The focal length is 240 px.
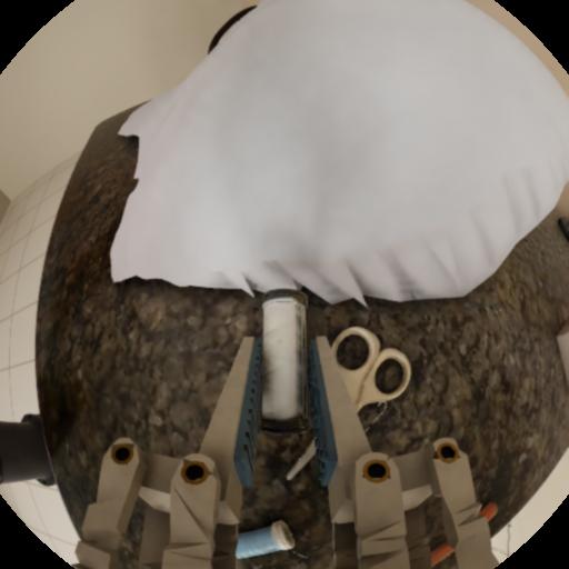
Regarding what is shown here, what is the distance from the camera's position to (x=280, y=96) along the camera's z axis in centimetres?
10.2

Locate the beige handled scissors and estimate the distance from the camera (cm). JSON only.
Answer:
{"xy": [359, 390], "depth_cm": 13.2}

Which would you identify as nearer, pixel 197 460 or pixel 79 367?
pixel 197 460

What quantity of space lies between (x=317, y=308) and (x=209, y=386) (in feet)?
0.282

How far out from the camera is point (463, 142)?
0.087m

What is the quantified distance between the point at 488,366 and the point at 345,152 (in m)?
0.186

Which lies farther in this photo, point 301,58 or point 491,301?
point 491,301

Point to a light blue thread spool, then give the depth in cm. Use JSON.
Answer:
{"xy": [256, 538], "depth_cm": 8.4}

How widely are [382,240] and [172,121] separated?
18.8 centimetres

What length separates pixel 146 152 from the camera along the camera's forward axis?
185 mm

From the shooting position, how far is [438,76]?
7.7cm

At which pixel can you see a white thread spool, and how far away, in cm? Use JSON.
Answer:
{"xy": [277, 400], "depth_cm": 8.5}

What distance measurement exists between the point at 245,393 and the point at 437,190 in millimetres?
123

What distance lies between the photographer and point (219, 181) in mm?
127

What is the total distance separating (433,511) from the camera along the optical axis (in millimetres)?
94

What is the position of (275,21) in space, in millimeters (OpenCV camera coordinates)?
(-6, -168, 90)

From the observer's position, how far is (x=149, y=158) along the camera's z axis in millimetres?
177

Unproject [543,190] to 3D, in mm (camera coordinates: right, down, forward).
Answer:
(192, -69, 95)

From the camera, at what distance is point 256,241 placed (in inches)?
5.13

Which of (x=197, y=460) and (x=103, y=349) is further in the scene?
(x=103, y=349)
